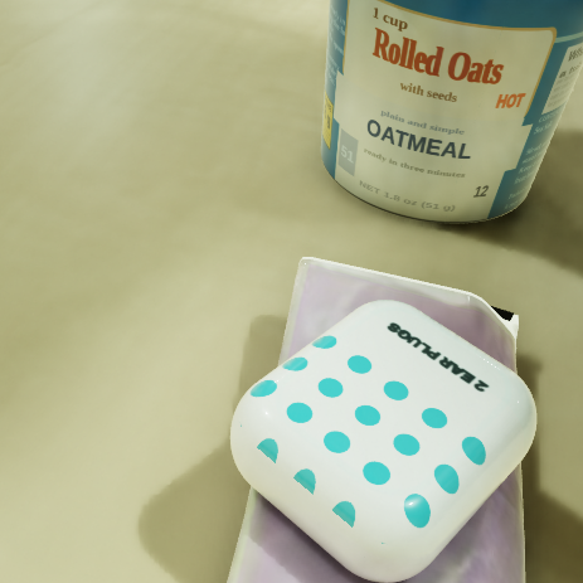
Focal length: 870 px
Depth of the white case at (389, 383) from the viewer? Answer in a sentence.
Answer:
As far as I can tell, the white case at (389, 383) is 16.2 cm from the camera.
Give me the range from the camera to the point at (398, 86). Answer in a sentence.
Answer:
The point at (398, 86) sits 24.6 cm from the camera.
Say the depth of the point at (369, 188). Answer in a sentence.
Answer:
The estimated depth of the point at (369, 188) from the camera is 27.4 cm.
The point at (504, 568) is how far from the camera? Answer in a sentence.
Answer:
The point at (504, 568) sits 16.7 cm from the camera.
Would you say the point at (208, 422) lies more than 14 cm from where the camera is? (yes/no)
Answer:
Yes
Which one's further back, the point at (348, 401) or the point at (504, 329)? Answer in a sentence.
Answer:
Of the point at (348, 401) and the point at (504, 329), the more distant from the viewpoint is the point at (504, 329).
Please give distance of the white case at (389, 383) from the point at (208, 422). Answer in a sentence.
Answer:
The distance of the white case at (389, 383) from the point at (208, 422) is about 5.7 cm.
